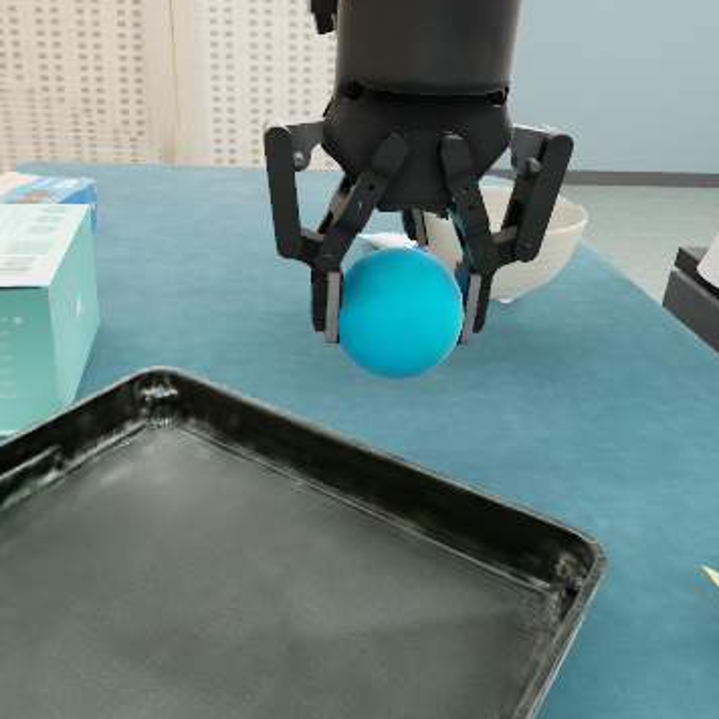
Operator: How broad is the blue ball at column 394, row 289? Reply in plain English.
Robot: 0.058 meters
